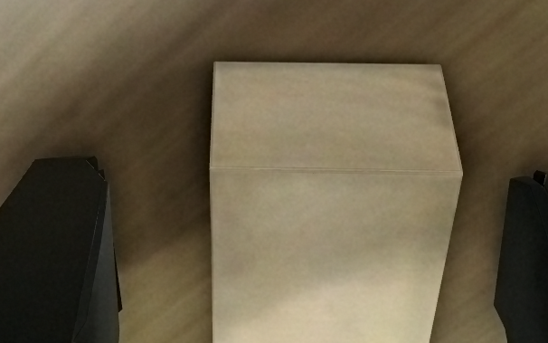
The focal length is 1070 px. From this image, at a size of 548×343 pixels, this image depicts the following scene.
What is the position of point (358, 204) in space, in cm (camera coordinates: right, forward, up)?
(1.0, 12.3, -0.4)

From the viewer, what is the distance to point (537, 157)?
14.2 centimetres

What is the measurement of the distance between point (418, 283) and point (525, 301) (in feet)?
0.04

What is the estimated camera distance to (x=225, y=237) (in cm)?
12.7

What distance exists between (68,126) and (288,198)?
3.4 centimetres

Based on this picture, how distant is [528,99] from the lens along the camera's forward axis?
0.14 m

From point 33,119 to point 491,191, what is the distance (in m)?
0.06

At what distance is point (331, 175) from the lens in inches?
4.72

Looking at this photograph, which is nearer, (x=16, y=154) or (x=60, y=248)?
(x=60, y=248)

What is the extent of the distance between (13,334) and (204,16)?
46 millimetres

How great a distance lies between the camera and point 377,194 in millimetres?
122

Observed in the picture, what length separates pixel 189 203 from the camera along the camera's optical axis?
14.5 cm

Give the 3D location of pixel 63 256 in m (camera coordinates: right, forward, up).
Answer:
(-0.023, 0.116, -0.009)

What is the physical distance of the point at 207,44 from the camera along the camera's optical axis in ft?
0.43

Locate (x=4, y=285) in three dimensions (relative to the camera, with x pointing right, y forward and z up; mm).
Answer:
(-28, 111, -12)

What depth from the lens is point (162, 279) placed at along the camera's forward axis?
153 millimetres

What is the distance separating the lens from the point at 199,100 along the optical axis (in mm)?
136

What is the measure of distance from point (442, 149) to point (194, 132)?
0.112 ft

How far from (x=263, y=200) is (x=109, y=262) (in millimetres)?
21
